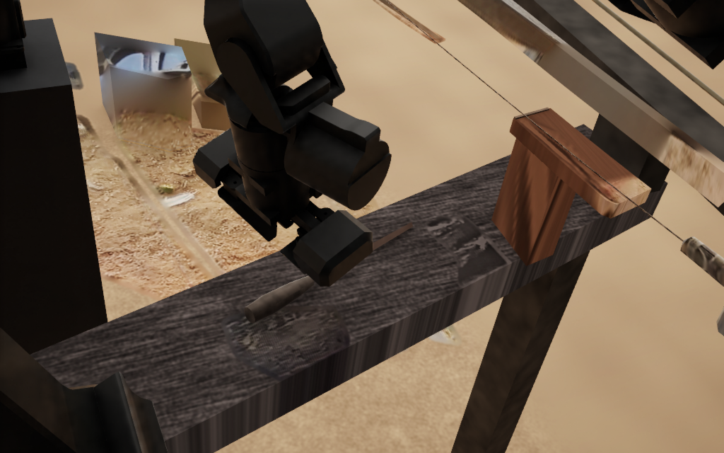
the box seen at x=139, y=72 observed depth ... 218.5 cm
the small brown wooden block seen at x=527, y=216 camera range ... 89.9 cm
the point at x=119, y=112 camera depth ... 229.5 cm
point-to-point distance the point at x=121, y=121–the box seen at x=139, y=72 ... 19.4 cm
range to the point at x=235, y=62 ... 57.2 cm
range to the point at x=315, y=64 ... 62.6 cm
